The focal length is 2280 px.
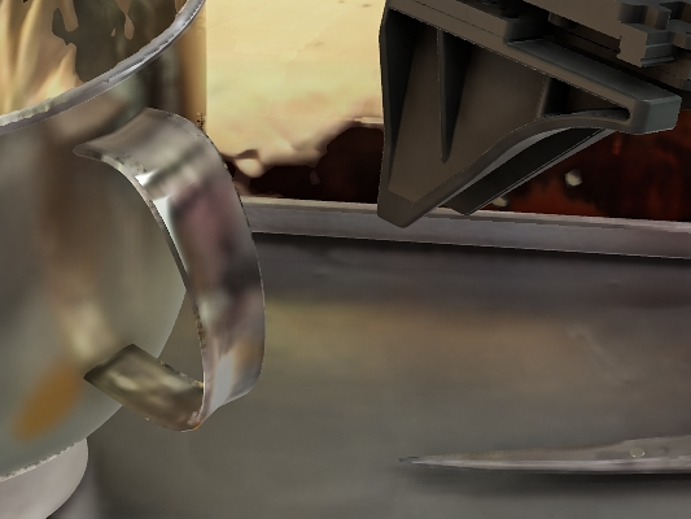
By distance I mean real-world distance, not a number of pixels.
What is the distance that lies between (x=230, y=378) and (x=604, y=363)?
21.8 centimetres

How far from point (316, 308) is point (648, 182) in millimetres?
143

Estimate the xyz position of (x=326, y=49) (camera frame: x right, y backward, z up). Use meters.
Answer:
(-0.008, -0.924, 0.085)

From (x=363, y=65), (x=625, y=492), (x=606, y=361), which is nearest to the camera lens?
(x=625, y=492)

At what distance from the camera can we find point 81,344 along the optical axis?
0.700 meters

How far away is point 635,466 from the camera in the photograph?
2.580ft

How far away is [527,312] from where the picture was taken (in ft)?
2.898

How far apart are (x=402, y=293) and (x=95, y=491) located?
161 mm

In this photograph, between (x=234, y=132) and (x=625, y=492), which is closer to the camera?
(x=625, y=492)

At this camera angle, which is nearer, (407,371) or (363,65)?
(407,371)

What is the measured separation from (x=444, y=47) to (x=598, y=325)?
0.210 metres

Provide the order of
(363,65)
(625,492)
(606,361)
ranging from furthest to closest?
(363,65) → (606,361) → (625,492)

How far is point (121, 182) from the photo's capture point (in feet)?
2.229

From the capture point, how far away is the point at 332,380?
0.852 meters

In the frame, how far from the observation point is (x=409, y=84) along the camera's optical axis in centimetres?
72.5

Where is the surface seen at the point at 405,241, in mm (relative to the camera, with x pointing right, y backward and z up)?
(24, -932, 7)

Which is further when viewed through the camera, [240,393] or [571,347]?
[571,347]

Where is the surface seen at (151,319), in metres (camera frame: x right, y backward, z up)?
(-0.062, -0.727, -0.019)

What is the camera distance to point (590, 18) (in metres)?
0.659

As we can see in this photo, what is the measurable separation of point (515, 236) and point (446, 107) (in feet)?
0.686

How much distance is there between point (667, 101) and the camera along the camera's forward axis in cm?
65.6

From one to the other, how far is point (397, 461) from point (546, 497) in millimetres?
57

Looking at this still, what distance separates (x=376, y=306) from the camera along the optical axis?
893mm
